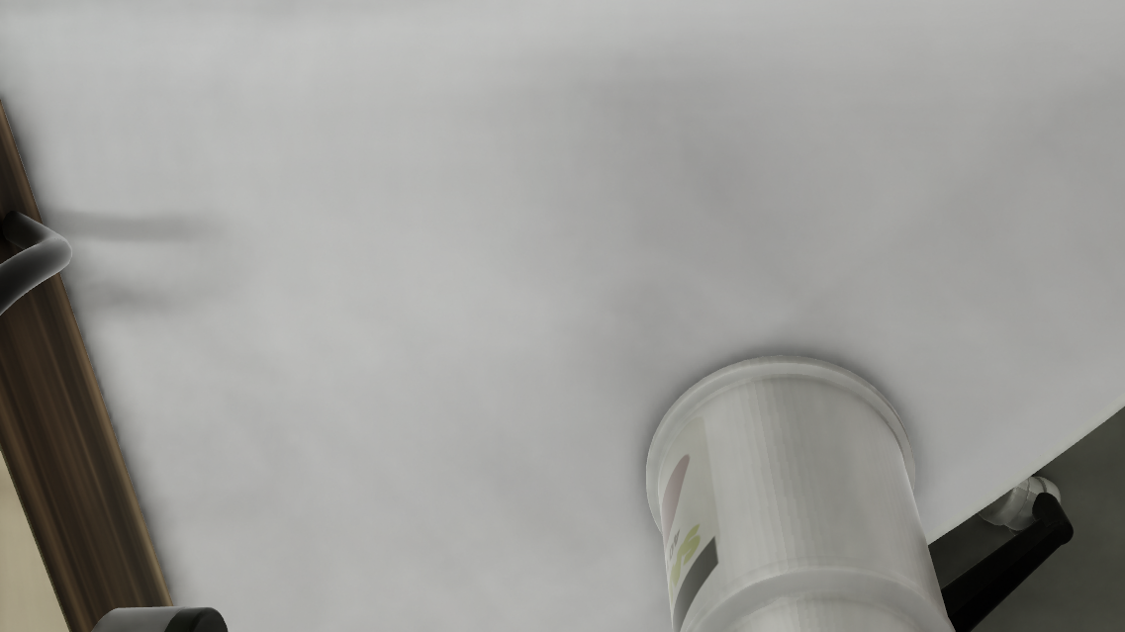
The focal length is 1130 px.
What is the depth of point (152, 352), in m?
0.193
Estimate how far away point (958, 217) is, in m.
0.183
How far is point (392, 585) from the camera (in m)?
0.207
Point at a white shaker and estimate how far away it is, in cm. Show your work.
Location: (778, 496)
Edges: (671, 612), (936, 576)
Span in pixels = √((936 - 671)² + (612 - 576)²) = 267 px
True span ≈ 3.6 cm
Distance = focal length · true span / span in pixels = 1130 · 3.6 / 267 = 15.2 cm
